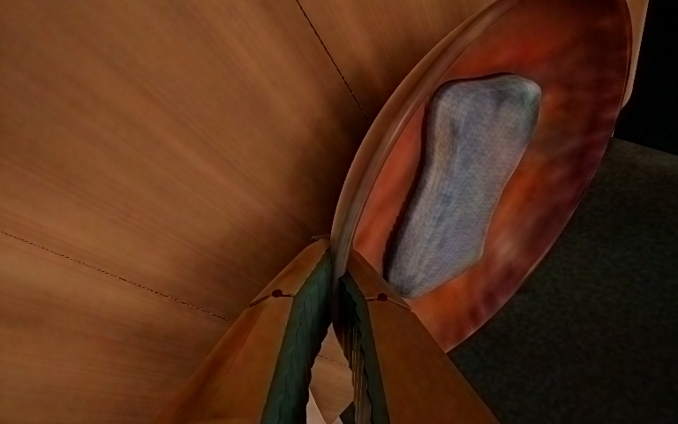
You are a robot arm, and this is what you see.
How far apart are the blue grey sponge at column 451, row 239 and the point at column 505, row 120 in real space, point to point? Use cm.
approximately 6.8 cm
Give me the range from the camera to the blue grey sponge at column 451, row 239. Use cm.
approximately 18.5 cm
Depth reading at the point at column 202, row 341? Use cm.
approximately 20.1 cm
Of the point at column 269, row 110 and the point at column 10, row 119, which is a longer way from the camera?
the point at column 269, row 110
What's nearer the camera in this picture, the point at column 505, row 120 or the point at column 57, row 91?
the point at column 57, row 91
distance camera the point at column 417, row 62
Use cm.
approximately 19.0 cm
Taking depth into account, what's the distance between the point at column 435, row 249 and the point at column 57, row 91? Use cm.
approximately 17.6 cm
